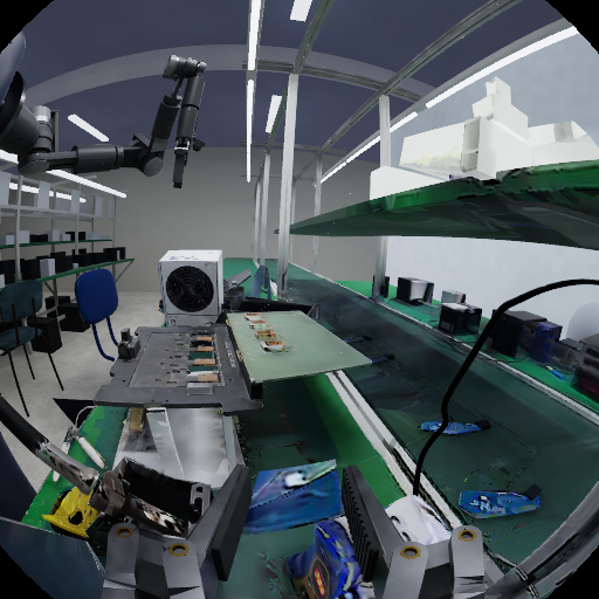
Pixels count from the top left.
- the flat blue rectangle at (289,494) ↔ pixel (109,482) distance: 140 millimeters
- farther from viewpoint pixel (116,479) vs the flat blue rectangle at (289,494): pixel (116,479)
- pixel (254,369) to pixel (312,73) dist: 1410 millimeters
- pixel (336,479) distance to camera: 123 millimeters
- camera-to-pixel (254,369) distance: 271 millimeters
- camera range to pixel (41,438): 113 millimeters
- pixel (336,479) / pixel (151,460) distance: 262 millimeters
